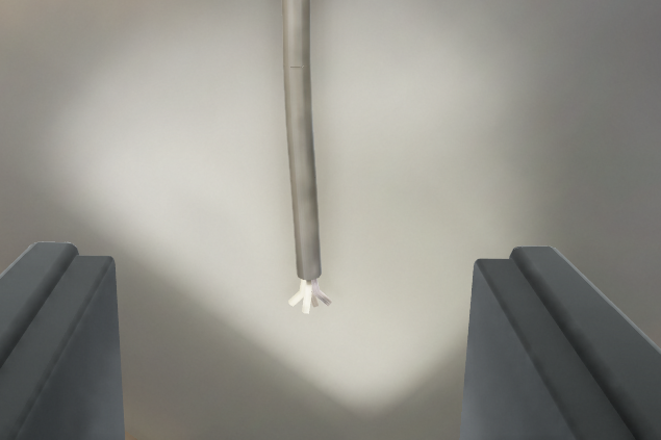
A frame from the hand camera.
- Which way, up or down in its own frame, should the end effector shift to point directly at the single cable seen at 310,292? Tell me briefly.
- It's down in the gripper's frame.
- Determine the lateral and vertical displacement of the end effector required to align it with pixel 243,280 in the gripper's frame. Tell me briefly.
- Shift 0.9 cm to the left and 2.1 cm down.
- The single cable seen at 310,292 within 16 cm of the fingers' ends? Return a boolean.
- true
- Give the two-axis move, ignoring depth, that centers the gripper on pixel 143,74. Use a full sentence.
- Pointing the fingers straight at pixel 143,74 calls for a shift of 2.3 cm to the left and 1.6 cm up.
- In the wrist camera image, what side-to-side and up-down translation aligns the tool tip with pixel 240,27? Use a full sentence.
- To line the gripper up with pixel 240,27, it should move 0.8 cm to the left and 2.3 cm up.
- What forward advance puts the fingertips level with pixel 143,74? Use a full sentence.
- Pixel 143,74 lies ahead of the gripper tips, along the gripper axis, by 6.6 cm.
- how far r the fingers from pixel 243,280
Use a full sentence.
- Distance from the claw tips to pixel 243,280 is estimated at 7.5 cm.
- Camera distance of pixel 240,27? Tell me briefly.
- Pixel 240,27 sits 13.0 cm from the camera.
